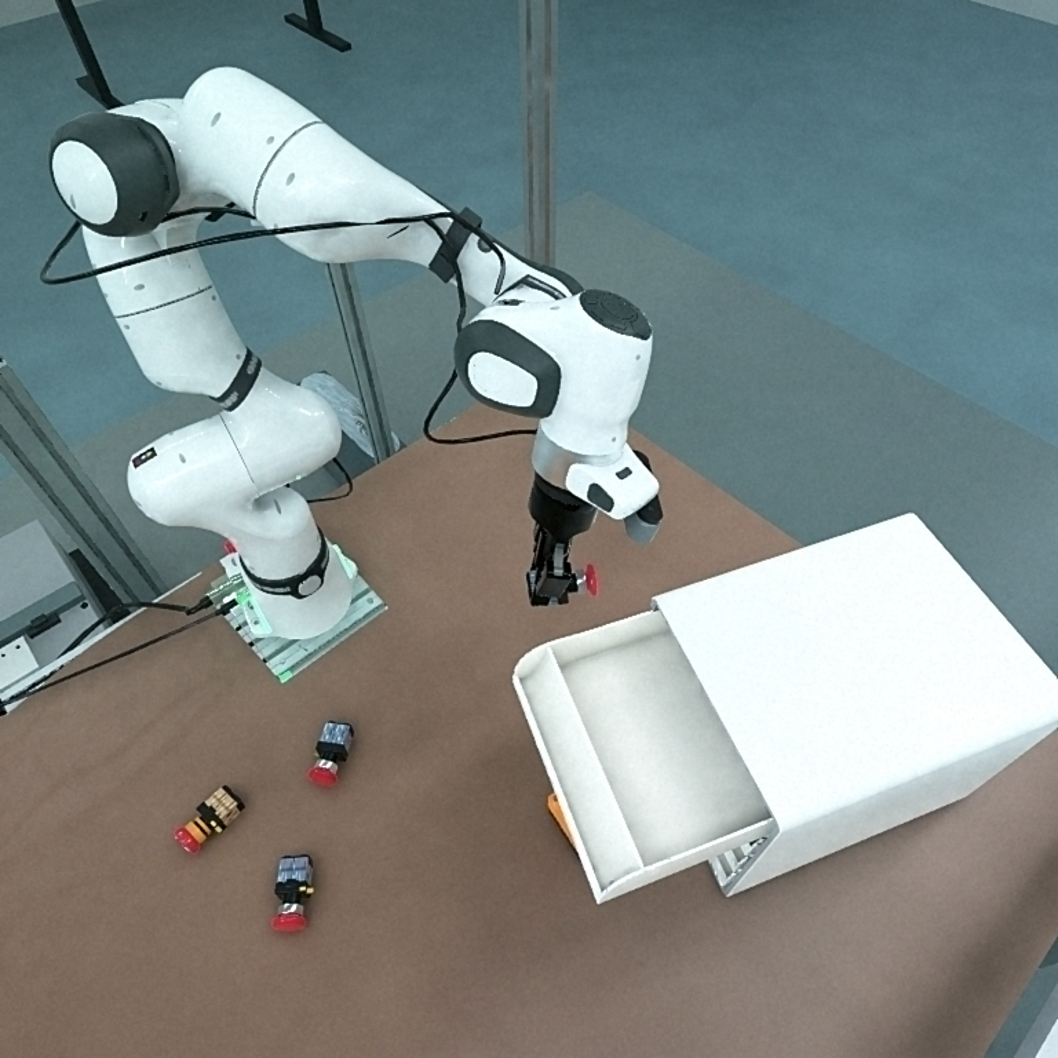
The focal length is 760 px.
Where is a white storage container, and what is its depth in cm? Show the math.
Pixel: (853, 701)
Opposite edges: (559, 801), (1002, 616)
Span in the image = sqrt((1002 - 559)^2 + (801 - 616)^2) = 480 px
Physical span ≈ 53.9 cm
Depth = focal length * physical span / span in the image = 760 * 53.9 / 480 = 85.3 cm
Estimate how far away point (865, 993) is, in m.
0.888
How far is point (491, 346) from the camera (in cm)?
67.8
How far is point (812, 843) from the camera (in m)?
0.851
